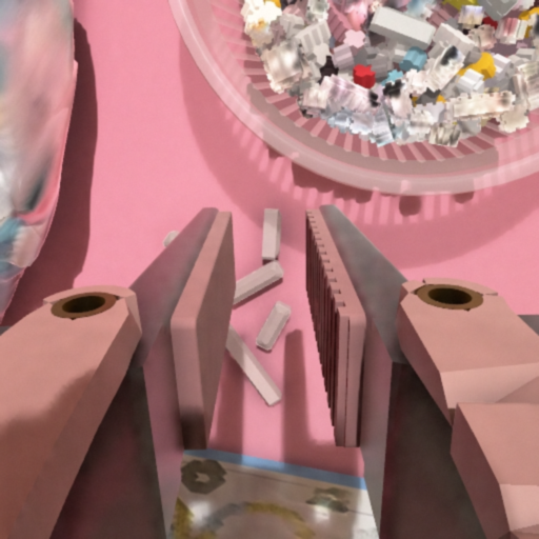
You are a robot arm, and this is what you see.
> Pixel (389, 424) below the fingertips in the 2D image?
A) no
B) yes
B)
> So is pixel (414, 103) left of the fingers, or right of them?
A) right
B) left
A)
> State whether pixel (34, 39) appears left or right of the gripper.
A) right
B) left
B)
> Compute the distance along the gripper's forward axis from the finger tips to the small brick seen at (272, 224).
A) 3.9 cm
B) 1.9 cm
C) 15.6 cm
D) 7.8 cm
D)
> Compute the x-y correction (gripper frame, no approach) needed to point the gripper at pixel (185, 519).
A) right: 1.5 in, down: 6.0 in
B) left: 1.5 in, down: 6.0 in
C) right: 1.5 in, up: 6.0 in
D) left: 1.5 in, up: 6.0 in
B)
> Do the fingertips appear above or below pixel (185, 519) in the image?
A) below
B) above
B)
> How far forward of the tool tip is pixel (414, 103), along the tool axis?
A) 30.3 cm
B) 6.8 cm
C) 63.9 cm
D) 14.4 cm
B)
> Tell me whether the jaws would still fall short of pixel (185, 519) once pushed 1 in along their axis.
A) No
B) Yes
B)
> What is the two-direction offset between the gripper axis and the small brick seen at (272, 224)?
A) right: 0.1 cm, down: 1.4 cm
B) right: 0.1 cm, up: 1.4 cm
A)
